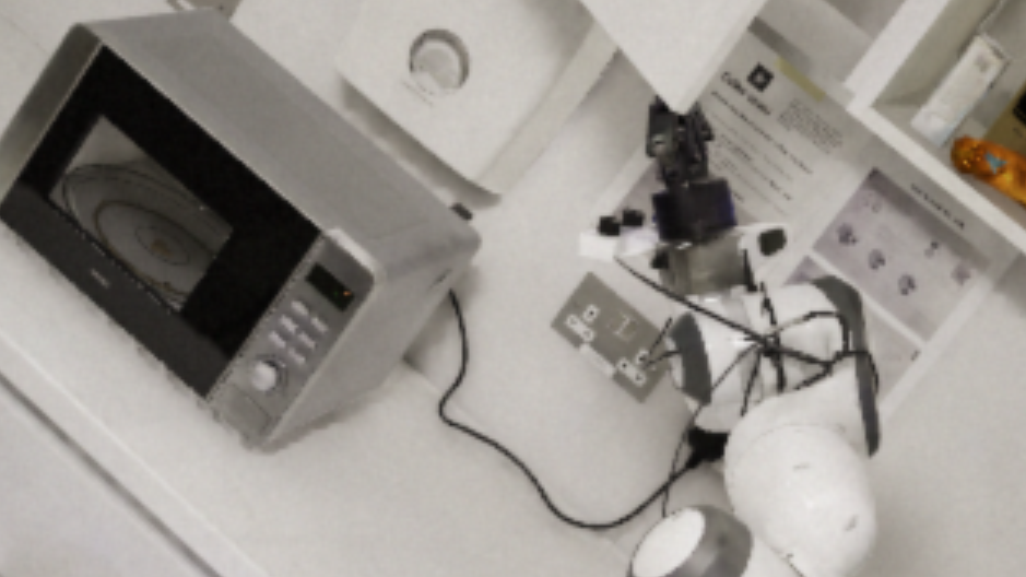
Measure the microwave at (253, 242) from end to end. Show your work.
True span ≈ 50.9 cm
Edge pixels: (39, 72), (399, 358)
Apparent span = √((399 − 39)² + (358 − 72)²) = 460 px
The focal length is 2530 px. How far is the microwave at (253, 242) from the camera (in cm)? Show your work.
Distance from the camera = focal length × true span / apparent span = 2530 × 50.9 / 460 = 279.9 cm
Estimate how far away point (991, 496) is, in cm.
283.2
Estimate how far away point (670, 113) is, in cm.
233.3
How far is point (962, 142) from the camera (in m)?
2.556
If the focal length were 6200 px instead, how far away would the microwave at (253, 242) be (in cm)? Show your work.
Distance from the camera = focal length × true span / apparent span = 6200 × 50.9 / 460 = 686.0 cm
